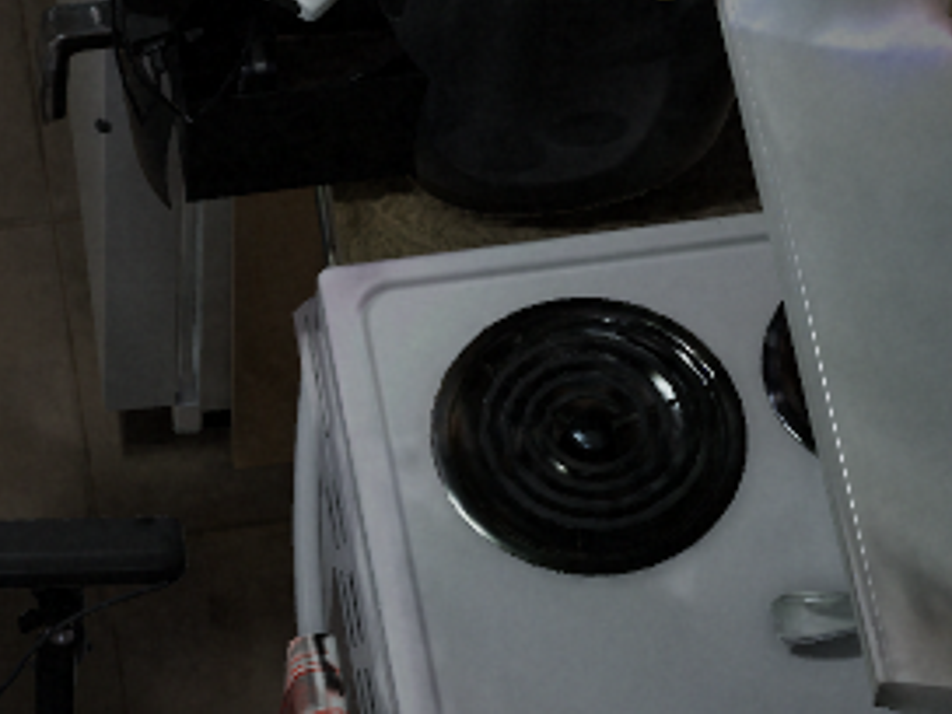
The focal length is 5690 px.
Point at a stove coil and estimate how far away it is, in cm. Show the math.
Location: (600, 428)
Edges: (490, 467), (707, 399)
Size in pixels = √((707 - 490)² + (467 - 399)²) = 227 px
Real size ≈ 17.2 cm
Distance = focal length × real size / size in pixels = 5690 × 17.2 / 227 = 431.1 cm
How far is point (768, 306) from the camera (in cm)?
426.4
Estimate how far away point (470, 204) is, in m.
4.33
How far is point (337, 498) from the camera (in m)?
4.24
